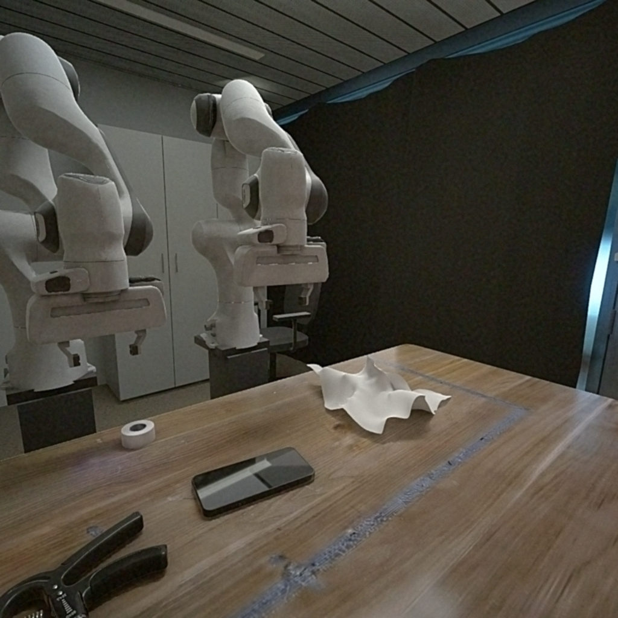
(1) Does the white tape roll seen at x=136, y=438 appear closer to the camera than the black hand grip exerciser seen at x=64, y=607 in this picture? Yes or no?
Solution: no
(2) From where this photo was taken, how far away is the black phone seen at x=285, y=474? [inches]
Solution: 21.5
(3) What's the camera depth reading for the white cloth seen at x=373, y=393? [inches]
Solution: 28.9
